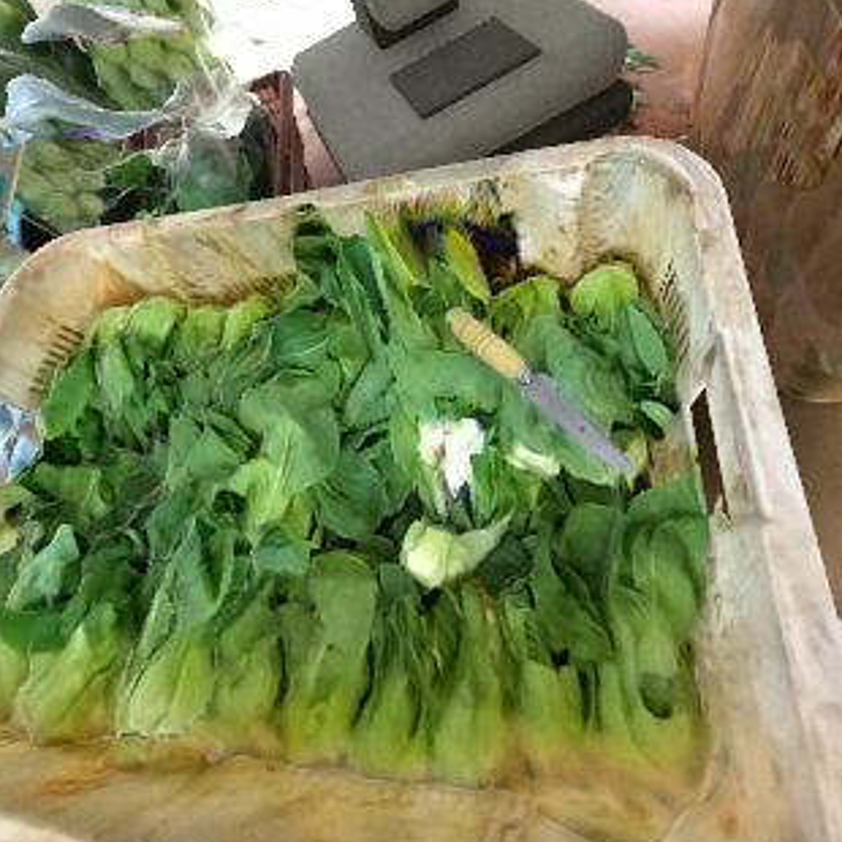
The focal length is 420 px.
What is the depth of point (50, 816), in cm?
23.0
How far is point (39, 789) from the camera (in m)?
0.254
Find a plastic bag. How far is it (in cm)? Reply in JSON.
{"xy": [52, 101], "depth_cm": 39.0}
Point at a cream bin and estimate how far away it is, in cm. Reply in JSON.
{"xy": [61, 816], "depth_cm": 23.1}
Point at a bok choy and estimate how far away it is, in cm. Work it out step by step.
Location: (441, 620)
Endpoints: (323, 772), (409, 206)
Size in pixels = √((409 − 323)² + (772 − 206)²) = 572 px
Actual size ≈ 46.4 cm
Depth = focal length × actual size / size in pixels = 420 × 46.4 / 572 = 34.1 cm
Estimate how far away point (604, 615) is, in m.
0.309
